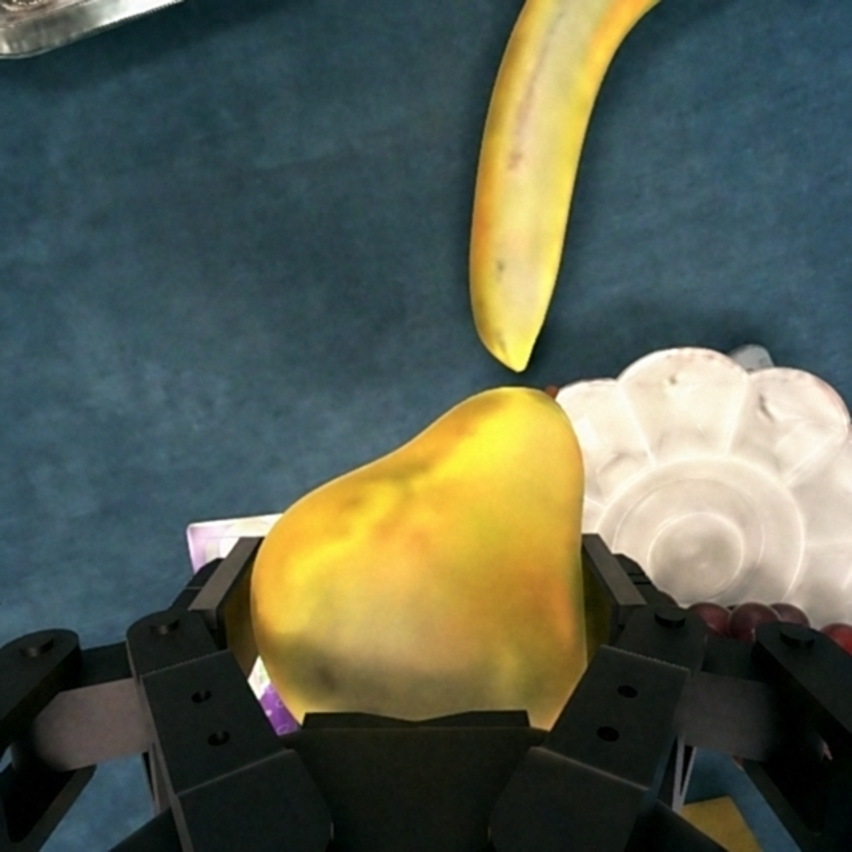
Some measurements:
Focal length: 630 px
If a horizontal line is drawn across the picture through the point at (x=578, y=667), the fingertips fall above it.
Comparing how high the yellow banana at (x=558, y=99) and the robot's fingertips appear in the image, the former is higher.
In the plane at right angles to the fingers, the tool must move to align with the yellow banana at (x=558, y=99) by 4.8 cm right and 13.0 cm up.
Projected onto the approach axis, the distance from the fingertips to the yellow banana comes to 9.5 cm.
